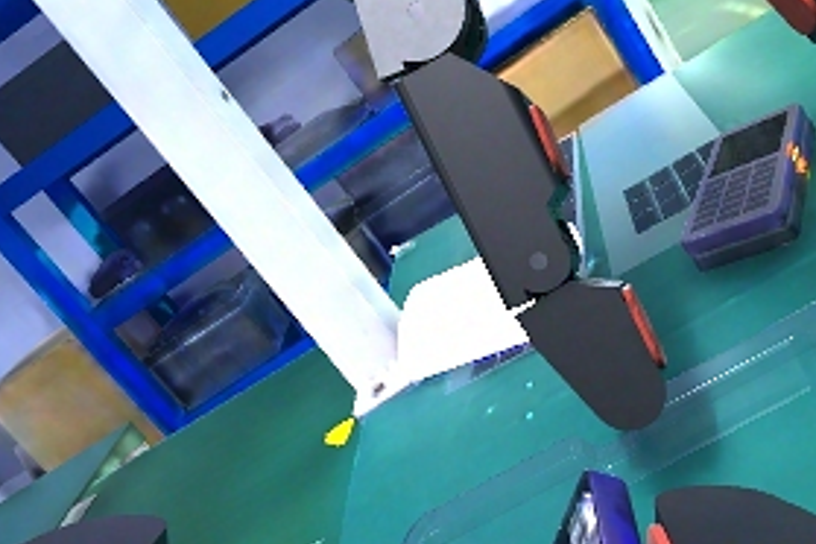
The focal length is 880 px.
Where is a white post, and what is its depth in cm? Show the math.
Pixel: (305, 270)
Endpoints: (136, 125), (210, 67)
Size in the image = √((210 − 136)² + (125 − 67)²) = 94 px
Actual size ≈ 5.6 cm
Distance = focal length × actual size ÷ size in the image = 880 × 5.6 ÷ 94 = 52.4 cm
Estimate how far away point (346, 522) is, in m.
0.435
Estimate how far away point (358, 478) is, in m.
0.469
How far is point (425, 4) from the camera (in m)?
0.301
